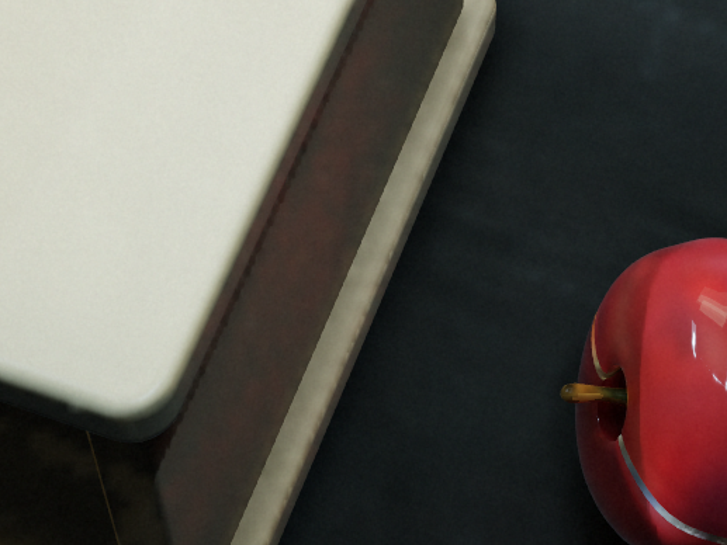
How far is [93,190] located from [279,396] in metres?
0.091

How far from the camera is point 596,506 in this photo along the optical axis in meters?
0.432

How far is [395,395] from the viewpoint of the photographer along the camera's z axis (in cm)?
44.3

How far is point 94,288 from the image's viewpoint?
1.076ft

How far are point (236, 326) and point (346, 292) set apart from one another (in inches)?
2.69

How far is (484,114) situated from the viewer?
0.472 metres

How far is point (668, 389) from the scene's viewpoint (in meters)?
0.388

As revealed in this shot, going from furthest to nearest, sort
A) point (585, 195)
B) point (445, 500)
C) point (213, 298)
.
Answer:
point (585, 195)
point (445, 500)
point (213, 298)

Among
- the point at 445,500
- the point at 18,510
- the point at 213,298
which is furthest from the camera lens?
the point at 445,500

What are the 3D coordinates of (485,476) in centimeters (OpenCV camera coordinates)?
(2.1, 3.6, 43.5)

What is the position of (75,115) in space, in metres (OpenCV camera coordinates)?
(-0.040, -0.022, 0.341)

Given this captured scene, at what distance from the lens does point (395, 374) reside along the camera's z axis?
1.462ft

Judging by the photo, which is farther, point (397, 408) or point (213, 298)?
point (397, 408)

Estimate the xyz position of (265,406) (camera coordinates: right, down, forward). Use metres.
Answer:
(-0.016, 0.022, 0.410)

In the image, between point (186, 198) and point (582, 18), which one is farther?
point (582, 18)

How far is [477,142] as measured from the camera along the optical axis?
0.469 metres

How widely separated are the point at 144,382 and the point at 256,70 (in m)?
0.050

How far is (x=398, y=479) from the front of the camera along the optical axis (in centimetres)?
43.5

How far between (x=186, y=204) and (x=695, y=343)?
9.4cm

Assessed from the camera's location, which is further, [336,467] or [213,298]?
[336,467]

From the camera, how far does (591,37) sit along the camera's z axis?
18.90 inches

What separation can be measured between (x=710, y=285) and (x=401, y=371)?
0.242 feet

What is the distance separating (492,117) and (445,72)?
0.015m
